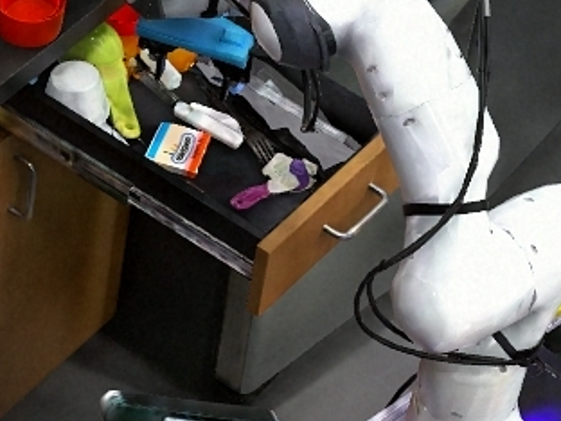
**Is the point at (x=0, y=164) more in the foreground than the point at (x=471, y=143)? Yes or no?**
no

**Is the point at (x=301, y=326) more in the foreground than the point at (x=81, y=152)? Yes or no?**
no

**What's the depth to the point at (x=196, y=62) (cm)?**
450 centimeters

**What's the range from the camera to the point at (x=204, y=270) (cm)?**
486 centimeters

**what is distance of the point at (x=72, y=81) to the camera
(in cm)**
434 centimeters

